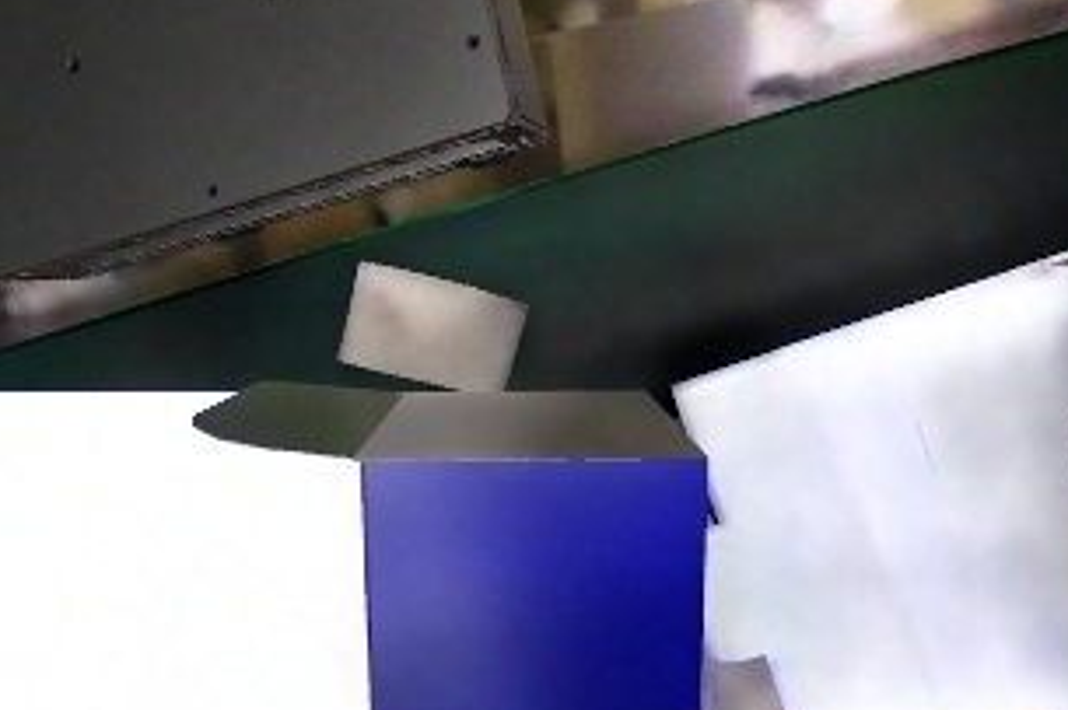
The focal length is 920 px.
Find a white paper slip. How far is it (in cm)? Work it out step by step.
Location: (439, 316)
Opposite edges: (350, 310), (514, 350)
Span in the image = √((514 - 350)² + (350 - 310)²) = 169 px
Real span ≈ 6.7 cm
Depth = focal length × real span / span in the image = 920 × 6.7 / 169 = 36.5 cm
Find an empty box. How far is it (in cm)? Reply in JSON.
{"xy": [968, 603], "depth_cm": 25.2}
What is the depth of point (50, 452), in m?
0.22
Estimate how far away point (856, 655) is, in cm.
26.0
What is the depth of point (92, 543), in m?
0.23
